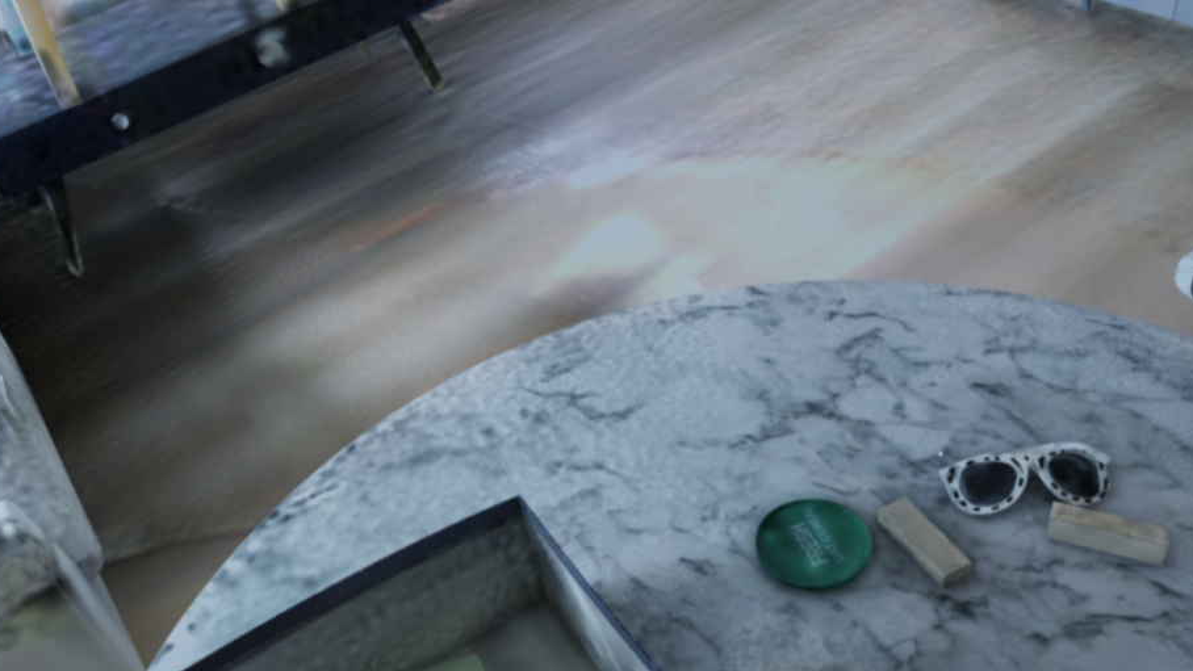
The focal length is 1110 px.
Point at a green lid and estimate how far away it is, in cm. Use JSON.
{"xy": [803, 536], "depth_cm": 83.9}
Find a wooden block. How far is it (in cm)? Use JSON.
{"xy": [1125, 535], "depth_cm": 76.8}
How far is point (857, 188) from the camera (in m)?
2.44
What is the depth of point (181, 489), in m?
2.11
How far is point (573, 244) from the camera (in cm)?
247.5
